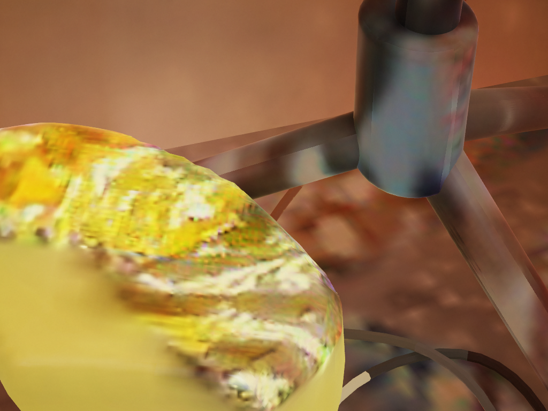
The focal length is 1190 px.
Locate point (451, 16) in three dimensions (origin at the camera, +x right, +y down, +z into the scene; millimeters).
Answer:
(45, -48, 302)

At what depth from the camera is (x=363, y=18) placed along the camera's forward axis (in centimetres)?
30.8

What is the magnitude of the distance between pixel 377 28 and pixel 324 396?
0.094 metres

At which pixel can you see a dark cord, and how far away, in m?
[420,350], 0.405 m

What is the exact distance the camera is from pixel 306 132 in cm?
34.0

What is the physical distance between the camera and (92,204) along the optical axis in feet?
0.981

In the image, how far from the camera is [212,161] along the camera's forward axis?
0.352 meters

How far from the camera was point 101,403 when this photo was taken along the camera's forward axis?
0.868 feet

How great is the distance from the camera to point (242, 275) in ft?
0.944

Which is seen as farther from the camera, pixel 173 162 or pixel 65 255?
pixel 173 162

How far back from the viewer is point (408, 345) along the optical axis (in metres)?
0.407

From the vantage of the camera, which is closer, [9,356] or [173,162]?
[9,356]

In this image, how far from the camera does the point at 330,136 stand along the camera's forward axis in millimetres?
335

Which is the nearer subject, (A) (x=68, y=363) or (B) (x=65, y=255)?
(A) (x=68, y=363)

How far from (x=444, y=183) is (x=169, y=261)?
87mm

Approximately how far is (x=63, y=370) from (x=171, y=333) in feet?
0.083

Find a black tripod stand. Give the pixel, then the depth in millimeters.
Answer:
[403, 71], 304 millimeters

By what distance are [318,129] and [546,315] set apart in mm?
85

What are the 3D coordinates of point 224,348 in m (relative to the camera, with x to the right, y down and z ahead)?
(-0.011, 0.032, 0.266)
